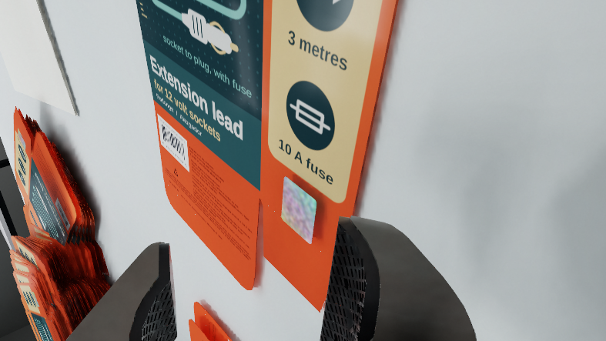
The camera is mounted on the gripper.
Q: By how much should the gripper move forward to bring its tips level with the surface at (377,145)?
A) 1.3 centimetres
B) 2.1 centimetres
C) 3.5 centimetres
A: C
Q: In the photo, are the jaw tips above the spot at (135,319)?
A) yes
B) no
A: A
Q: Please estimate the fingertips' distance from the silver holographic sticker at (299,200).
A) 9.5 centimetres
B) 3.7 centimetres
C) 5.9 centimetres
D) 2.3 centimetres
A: C
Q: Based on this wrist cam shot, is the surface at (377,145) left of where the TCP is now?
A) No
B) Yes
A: A
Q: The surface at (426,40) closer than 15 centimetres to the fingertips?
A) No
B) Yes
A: B
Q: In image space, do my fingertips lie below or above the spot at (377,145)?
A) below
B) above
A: A
